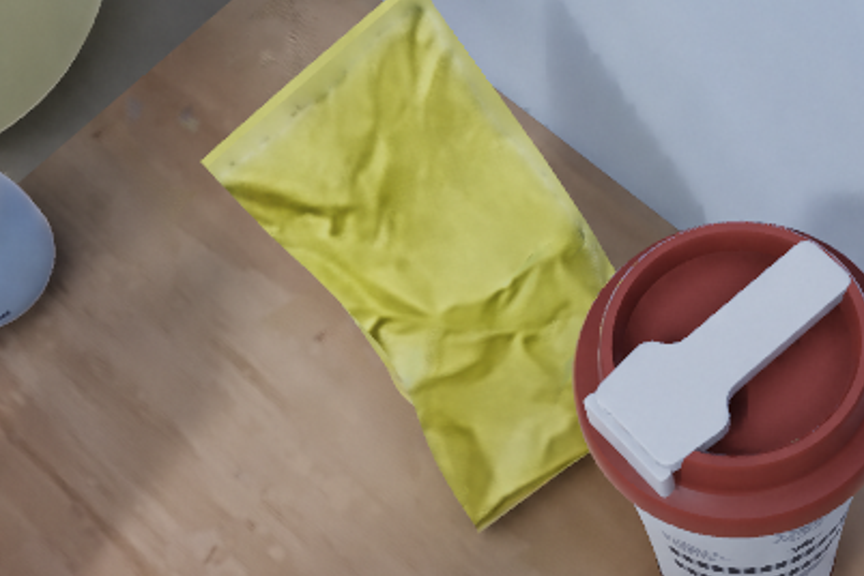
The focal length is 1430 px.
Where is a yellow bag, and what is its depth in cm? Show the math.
Location: (465, 235)
Endpoints: (356, 322), (554, 175)
Apparent size = √((554 − 356)² + (322 − 175)²) = 247 px
Real size ≈ 7.9 cm
Distance = focal length × real size ÷ apparent size = 1430 × 7.9 ÷ 247 = 45.7 cm
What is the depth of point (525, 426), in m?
0.511
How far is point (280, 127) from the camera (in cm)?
42.1
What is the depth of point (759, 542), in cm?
38.4
